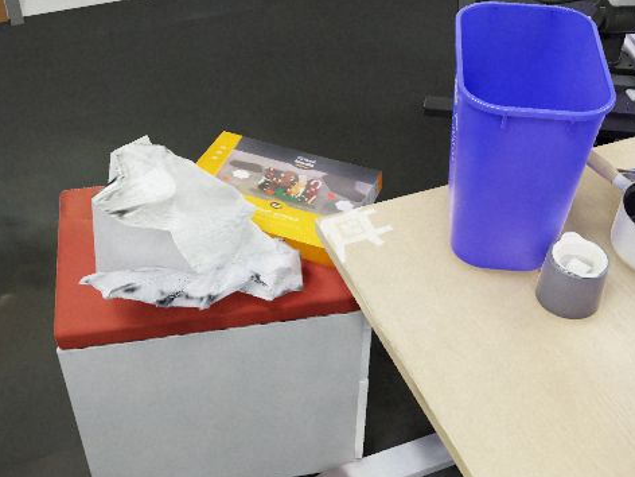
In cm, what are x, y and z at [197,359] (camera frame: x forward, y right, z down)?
(156.7, -21.7, 21.7)

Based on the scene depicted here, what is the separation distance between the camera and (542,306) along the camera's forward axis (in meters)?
1.262

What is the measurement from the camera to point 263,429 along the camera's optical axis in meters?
1.746

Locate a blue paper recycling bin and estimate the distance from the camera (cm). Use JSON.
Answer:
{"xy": [517, 104], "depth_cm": 140.4}

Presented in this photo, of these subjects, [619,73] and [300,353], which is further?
[619,73]

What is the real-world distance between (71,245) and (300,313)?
0.450 meters

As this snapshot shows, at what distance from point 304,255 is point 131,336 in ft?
1.117

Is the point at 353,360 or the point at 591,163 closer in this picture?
the point at 591,163

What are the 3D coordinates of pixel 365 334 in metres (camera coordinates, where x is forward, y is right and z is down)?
(1.616, 0.089, 0.179)

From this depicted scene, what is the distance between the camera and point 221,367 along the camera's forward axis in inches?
62.78

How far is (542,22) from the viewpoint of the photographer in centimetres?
131.4

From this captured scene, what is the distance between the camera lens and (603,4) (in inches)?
65.46

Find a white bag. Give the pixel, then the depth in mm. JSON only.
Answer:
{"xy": [158, 256], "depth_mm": 1402}

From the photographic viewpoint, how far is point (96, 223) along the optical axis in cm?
134.2

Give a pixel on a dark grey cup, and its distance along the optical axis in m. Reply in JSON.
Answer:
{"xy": [584, 303], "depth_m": 1.228}

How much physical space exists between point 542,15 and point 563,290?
417mm

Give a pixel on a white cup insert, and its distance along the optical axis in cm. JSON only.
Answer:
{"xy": [583, 253], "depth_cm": 125.6}

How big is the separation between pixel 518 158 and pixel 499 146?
33 mm

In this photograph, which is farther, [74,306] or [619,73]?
[619,73]

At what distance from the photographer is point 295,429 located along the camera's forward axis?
1.767 metres

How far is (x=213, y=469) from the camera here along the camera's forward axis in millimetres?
1805
